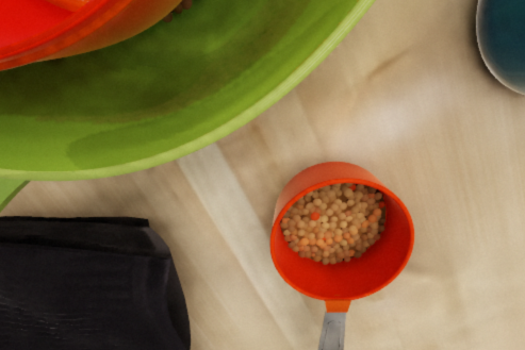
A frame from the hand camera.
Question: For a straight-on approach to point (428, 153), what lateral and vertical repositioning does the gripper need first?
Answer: 6.9 cm to the right, then 4.0 cm up

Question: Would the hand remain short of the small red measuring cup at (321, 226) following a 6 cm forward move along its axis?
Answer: yes

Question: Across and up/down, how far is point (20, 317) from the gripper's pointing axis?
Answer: 16.4 cm to the left, then 4.7 cm down

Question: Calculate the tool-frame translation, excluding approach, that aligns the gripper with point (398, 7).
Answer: 4.1 cm to the right, then 11.3 cm up

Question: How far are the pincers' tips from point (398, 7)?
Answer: 14.9 cm

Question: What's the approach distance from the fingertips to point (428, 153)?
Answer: 8.9 cm

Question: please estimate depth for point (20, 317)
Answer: 14.9 cm

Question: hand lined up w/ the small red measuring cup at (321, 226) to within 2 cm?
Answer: yes

